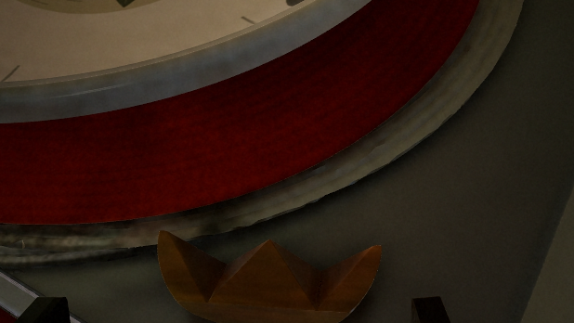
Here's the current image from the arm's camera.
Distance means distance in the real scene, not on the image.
Straight-line distance, point (502, 257) to point (275, 28): 5 inches.
The camera is separated from point (289, 40) by 7 inches.
Along the camera's viewing axis, point (504, 195) is 9 inches out.
The depth of point (170, 41) exceeds that of point (275, 28) by 3 inches.
